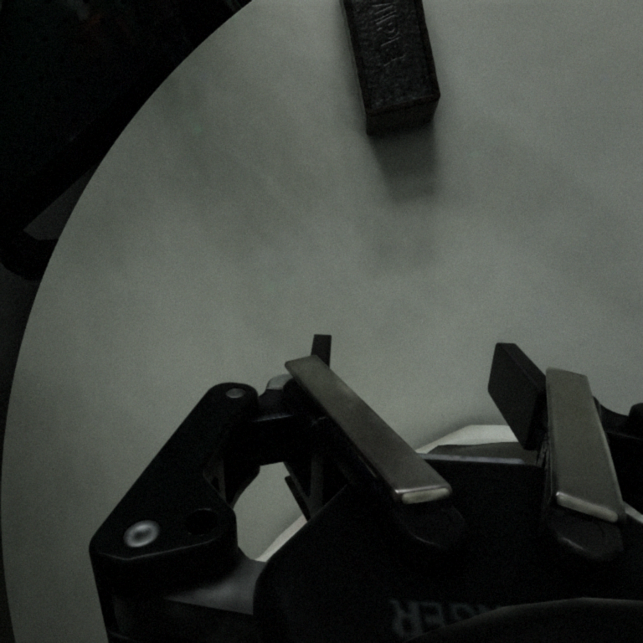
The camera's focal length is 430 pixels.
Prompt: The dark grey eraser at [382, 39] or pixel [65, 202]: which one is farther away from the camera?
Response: pixel [65, 202]

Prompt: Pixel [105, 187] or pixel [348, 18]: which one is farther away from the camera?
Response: pixel [105, 187]

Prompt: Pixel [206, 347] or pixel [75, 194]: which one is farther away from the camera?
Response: pixel [75, 194]

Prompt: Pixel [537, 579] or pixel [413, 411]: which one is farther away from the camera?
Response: pixel [413, 411]

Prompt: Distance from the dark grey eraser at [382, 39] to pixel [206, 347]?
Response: 241 millimetres

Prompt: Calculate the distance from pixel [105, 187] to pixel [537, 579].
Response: 358 millimetres

